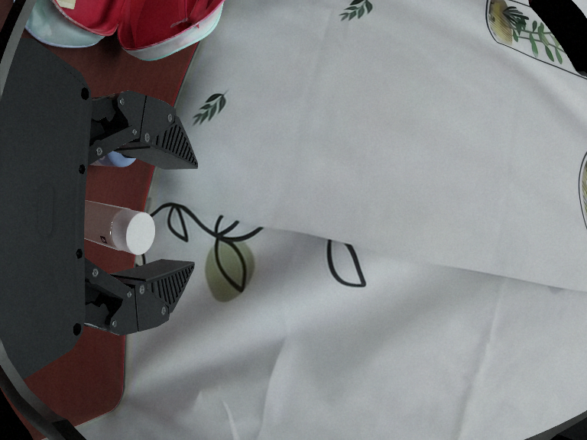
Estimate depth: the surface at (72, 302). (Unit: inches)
2.5 inches.
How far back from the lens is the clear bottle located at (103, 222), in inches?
8.1 inches.
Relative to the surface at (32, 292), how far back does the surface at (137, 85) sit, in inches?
10.6 inches.
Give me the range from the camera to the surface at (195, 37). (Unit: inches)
9.6 inches.
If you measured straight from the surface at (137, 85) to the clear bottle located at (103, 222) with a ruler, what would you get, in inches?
8.5 inches.
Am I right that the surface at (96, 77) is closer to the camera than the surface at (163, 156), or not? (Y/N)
N.
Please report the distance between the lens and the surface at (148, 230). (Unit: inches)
8.8 inches.
